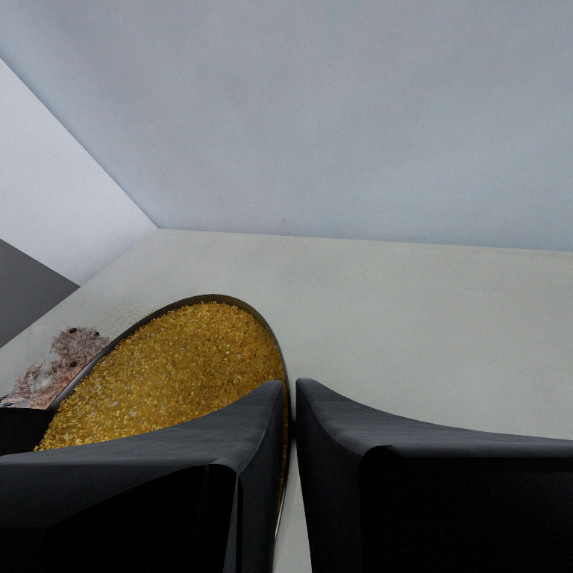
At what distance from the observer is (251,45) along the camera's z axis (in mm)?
205

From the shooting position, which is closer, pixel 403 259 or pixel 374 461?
pixel 374 461

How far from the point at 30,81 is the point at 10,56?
0.038 m

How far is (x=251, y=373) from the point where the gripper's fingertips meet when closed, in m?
0.025

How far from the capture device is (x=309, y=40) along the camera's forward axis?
183 millimetres

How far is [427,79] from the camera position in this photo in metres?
0.166

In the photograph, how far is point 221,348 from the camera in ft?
0.364

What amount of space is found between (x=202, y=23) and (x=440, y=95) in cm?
26.2

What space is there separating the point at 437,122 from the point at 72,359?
18.31 inches

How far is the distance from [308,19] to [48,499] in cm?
30.2

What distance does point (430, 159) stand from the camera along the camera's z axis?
8.04 inches

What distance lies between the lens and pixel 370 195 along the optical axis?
0.262m

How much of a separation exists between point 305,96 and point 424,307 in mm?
271

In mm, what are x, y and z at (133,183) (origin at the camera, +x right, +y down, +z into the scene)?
(-446, -302, 564)

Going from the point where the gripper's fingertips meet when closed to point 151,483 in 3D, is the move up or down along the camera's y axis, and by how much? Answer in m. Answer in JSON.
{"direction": "up", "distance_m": 0.018}

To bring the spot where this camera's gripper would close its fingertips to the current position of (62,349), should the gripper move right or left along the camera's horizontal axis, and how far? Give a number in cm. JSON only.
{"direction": "left", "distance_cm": 26.1}

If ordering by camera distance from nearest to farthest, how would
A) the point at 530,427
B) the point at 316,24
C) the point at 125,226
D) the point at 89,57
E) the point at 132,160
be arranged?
the point at 530,427 < the point at 316,24 < the point at 89,57 < the point at 132,160 < the point at 125,226

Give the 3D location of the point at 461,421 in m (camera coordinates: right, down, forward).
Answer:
(0.135, 0.104, 0.149)

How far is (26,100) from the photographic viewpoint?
0.466 meters

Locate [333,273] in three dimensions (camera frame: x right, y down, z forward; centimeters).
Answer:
(7.1, -2.0, 29.2)

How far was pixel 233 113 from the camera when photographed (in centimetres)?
27.0

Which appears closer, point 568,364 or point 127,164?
point 568,364

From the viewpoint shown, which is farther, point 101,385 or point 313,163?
point 313,163

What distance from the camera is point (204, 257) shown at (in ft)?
1.511

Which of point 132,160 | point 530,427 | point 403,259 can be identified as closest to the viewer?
point 530,427

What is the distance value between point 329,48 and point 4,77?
0.771 metres

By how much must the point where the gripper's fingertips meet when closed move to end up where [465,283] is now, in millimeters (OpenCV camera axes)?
(199, -49, 140)
